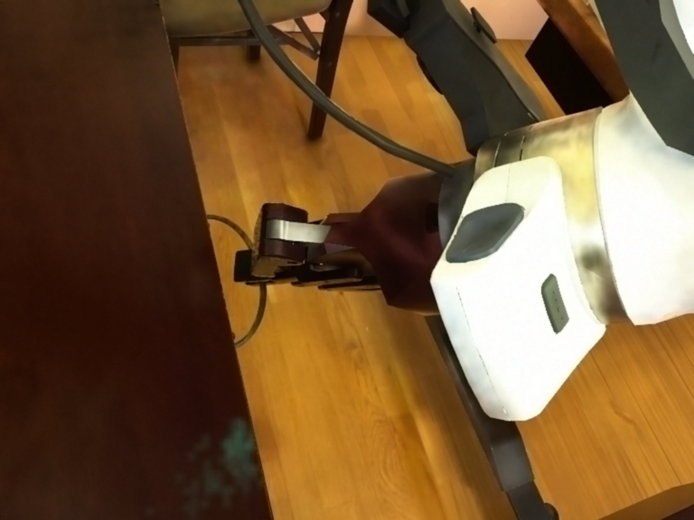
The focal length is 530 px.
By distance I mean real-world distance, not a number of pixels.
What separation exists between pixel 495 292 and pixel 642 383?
1.34 metres

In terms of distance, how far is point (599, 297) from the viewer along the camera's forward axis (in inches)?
7.52

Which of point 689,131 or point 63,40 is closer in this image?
point 689,131

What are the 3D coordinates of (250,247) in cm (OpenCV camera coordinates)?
(-6.3, -0.8, 34.7)

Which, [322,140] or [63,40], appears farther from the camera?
[322,140]

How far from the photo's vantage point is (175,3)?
0.84 m

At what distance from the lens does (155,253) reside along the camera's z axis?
0.670 ft

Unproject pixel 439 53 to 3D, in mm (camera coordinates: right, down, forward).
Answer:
(37, -83, 212)

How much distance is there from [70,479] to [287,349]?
3.206 ft

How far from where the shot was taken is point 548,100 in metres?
1.79

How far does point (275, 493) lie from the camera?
3.130ft

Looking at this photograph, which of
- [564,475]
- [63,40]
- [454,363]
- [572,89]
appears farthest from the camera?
[564,475]

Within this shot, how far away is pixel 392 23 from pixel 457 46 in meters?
0.03

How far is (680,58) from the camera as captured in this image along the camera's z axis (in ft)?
0.46

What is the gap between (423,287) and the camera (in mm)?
241

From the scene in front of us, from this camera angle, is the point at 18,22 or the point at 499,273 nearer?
the point at 499,273

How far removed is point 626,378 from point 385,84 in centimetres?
105.2

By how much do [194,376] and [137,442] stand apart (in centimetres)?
3.7

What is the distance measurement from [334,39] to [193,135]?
1.428 feet

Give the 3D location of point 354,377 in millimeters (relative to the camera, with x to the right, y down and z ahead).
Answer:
(16, 246, 1105)

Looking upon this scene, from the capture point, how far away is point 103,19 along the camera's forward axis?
253mm

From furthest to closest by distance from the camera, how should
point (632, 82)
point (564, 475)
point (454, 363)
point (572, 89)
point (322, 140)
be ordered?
point (322, 140), point (564, 475), point (454, 363), point (572, 89), point (632, 82)

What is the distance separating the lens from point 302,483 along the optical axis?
974 mm
